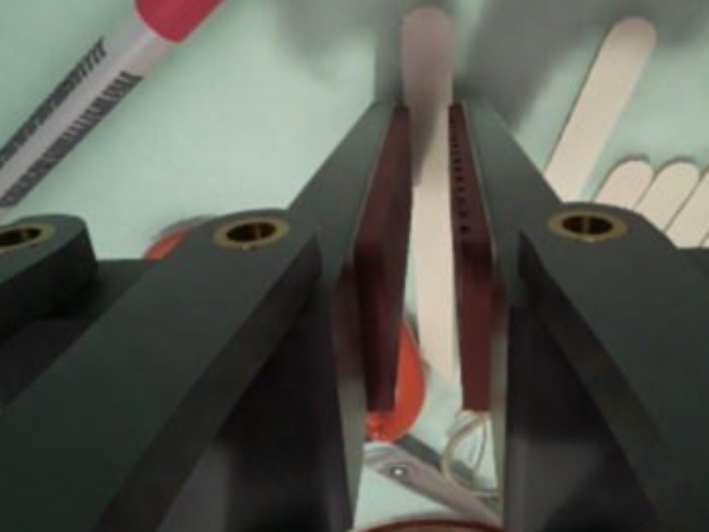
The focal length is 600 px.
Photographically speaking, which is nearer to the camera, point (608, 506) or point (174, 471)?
point (174, 471)

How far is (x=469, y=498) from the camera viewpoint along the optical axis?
230mm

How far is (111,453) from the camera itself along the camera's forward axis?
0.028m

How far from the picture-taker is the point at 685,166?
0.402ft

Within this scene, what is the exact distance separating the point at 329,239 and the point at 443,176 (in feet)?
0.251

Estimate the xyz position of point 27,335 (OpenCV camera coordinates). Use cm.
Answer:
(-2.5, 0.5, 5.0)

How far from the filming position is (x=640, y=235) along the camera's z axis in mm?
43

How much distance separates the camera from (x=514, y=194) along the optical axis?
67mm

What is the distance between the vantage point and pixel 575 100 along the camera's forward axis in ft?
0.382

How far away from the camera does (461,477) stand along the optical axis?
0.741 feet

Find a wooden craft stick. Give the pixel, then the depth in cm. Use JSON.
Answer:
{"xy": [634, 41], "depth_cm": 10.6}

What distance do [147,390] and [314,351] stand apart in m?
0.018

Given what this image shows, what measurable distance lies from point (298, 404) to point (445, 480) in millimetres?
187

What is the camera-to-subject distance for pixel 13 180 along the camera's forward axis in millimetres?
134

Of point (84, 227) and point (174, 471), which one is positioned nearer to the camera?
point (174, 471)

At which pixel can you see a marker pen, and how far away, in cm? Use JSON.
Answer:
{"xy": [9, 166], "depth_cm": 13.2}

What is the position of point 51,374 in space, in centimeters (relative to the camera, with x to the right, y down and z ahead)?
(-1.6, 0.6, 3.4)

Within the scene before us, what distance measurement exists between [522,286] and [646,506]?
0.076 ft
